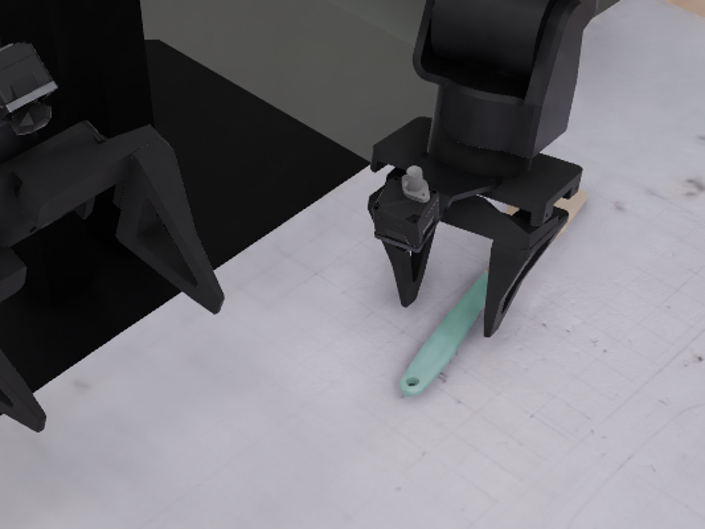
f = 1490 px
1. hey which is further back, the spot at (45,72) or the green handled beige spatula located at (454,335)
The green handled beige spatula located at (454,335)
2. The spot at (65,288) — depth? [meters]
1.420 m
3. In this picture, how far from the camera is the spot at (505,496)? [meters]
0.771 m
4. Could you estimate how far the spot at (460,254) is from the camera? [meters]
0.914 m
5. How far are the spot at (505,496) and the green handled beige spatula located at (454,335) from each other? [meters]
0.114 m
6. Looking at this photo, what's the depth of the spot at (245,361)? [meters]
0.846 m
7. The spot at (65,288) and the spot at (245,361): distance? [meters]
0.613 m
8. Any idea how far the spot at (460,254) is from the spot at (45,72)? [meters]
0.367 m
